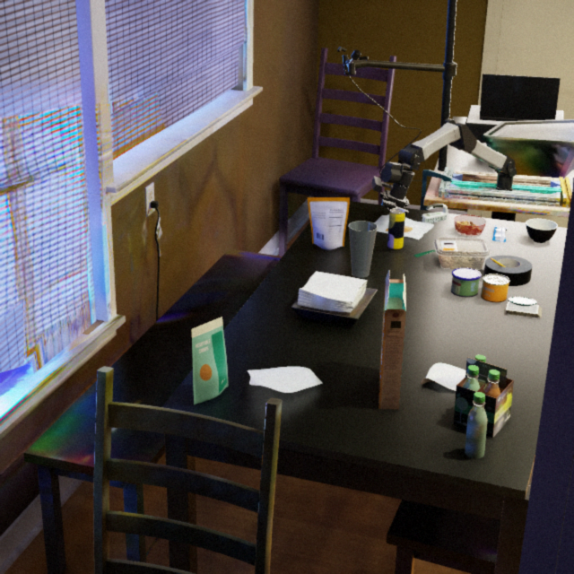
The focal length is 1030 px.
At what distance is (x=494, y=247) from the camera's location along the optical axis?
3.70 m

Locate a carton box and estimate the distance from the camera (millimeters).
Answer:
(387, 356), 2610 millimeters

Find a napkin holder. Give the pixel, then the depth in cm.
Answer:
[369, 292], 324.9 cm

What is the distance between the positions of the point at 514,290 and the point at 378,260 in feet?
1.58

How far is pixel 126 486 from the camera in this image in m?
2.94

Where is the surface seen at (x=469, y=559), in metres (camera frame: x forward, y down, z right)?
(2.597, 0.685, 0.459)

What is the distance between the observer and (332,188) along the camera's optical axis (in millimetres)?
5137

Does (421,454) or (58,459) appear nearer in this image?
(421,454)

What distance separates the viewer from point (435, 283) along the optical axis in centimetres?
340.4

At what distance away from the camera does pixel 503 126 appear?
4364 millimetres

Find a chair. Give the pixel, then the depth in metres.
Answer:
(139, 415), 2.244 metres

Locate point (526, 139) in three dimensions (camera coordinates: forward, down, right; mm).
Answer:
(4183, -598, 969)

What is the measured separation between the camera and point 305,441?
2530mm

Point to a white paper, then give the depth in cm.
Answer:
[424,228], 385.4 cm

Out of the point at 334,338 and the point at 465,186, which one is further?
the point at 465,186

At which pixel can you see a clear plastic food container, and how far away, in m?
(469, 253), 3.470 m

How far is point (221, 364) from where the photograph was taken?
2.70m

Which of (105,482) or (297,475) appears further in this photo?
(297,475)

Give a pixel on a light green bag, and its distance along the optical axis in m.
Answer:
(209, 335), 2.641 m

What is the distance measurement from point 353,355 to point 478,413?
1.905 ft

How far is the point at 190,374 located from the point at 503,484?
90.8 centimetres

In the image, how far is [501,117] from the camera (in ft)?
15.43

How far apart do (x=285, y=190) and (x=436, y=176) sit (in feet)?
4.29
